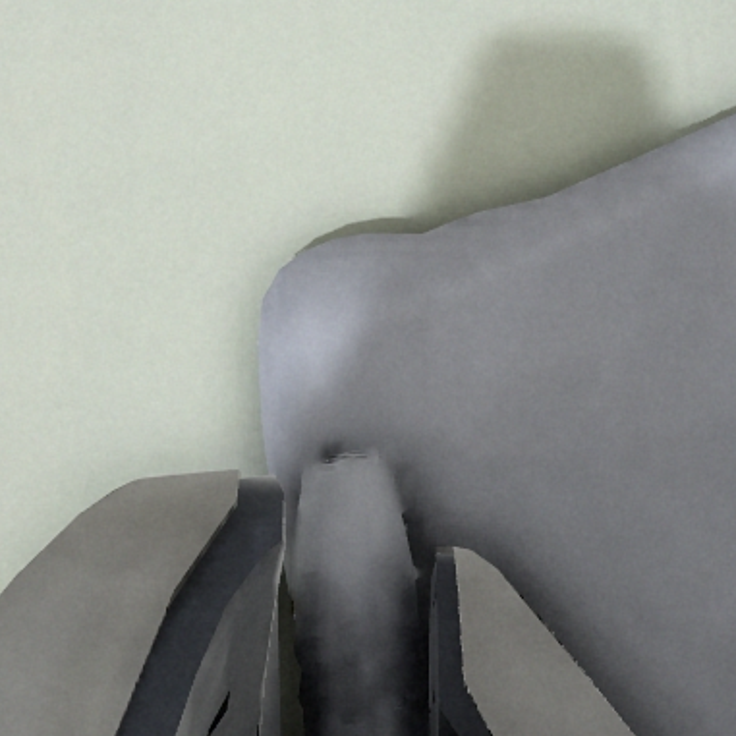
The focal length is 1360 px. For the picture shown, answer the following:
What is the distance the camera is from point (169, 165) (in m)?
0.13

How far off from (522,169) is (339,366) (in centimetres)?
2.5

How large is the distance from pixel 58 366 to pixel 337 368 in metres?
0.03

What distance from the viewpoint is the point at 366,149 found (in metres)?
0.12

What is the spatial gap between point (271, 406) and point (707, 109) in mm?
48

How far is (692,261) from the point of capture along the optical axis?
0.12 metres

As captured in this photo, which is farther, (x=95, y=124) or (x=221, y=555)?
(x=95, y=124)

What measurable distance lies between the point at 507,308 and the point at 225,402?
0.090 ft

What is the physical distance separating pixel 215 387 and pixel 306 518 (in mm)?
20

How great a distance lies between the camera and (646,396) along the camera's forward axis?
11.9cm

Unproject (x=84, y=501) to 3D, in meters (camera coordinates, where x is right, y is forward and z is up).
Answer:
(-0.026, 0.126, -0.012)

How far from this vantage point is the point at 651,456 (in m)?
0.12

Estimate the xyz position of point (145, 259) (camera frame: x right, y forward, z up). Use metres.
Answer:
(-0.021, 0.126, 0.010)

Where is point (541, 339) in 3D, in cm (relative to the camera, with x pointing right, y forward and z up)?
(1.5, 11.9, 0.3)

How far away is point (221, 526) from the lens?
0.08 meters

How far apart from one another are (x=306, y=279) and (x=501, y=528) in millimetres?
28

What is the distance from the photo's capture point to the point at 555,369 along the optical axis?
0.12m

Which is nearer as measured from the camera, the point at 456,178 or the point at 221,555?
the point at 221,555

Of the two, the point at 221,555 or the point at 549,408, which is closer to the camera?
the point at 221,555

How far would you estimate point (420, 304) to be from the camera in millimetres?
121

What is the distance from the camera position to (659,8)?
0.407 feet
